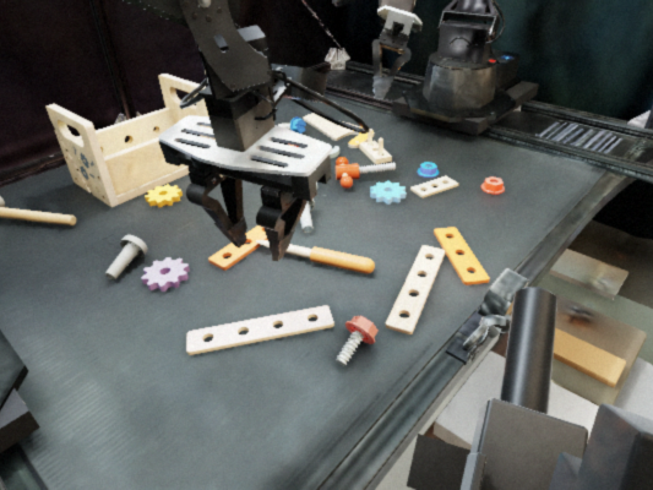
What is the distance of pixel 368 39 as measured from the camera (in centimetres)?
118.7

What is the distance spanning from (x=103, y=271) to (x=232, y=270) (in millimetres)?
160

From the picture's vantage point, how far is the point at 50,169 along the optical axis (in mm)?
809

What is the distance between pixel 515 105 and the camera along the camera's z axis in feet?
2.95

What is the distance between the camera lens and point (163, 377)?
0.45m

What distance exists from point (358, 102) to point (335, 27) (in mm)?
297

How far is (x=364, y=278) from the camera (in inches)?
21.85

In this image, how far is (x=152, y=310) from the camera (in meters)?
0.52

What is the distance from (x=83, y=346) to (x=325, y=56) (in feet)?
3.29

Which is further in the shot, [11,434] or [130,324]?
[130,324]

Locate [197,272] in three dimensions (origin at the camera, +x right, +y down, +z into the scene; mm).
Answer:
(-157, 34, 573)

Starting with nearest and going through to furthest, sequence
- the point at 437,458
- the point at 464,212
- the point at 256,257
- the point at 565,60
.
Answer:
1. the point at 437,458
2. the point at 256,257
3. the point at 464,212
4. the point at 565,60

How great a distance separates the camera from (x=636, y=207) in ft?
3.14

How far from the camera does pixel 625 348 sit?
70.8 centimetres

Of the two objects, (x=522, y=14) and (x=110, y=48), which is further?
(x=522, y=14)

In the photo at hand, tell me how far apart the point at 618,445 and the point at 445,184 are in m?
0.66

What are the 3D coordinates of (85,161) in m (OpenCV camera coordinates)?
(-0.355, -0.123, 0.687)
